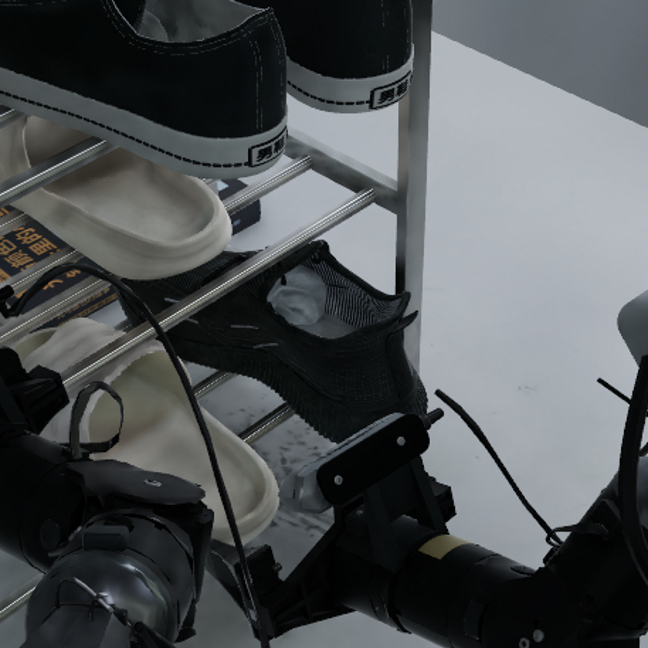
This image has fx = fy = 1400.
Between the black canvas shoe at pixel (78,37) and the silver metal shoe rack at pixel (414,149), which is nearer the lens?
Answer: the black canvas shoe
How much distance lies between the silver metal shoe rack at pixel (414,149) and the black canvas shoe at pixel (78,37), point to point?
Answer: about 10.6 in
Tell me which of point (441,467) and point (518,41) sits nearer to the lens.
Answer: point (441,467)
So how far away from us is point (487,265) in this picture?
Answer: about 49.2 in
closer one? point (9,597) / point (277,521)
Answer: point (9,597)
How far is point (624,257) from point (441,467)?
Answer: about 12.4 in
